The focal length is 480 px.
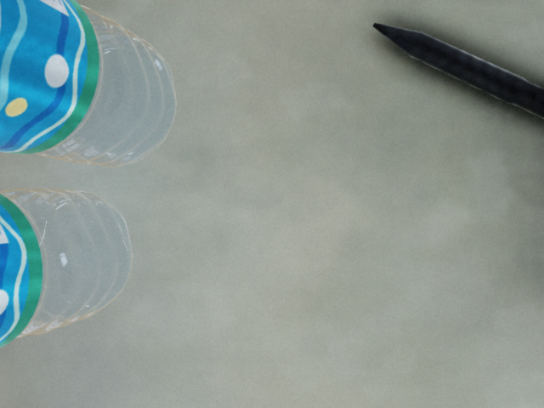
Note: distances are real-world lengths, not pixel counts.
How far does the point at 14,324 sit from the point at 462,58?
0.18m

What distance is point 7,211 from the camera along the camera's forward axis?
0.15 metres

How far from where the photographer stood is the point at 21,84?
0.12 metres

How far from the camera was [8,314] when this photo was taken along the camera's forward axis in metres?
0.15

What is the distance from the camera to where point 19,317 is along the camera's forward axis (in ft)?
0.50

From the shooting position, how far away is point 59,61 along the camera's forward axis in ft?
0.44

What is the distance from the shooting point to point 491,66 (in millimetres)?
172

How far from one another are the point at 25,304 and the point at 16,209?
0.103 feet

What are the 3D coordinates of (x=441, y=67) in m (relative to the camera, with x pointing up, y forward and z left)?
(0.051, 0.178, -0.063)

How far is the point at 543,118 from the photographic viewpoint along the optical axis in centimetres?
17.2

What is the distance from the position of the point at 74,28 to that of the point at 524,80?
0.495 feet

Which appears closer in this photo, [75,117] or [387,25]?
[75,117]

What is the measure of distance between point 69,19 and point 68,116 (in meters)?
0.03

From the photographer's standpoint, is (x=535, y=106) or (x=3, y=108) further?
(x=535, y=106)

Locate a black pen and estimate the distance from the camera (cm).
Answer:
(488, 76), 17.1 cm

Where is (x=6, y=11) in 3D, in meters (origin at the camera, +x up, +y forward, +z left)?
(0.047, 0.116, 0.064)

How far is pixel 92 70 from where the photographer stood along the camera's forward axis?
148mm

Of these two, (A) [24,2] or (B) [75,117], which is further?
(B) [75,117]
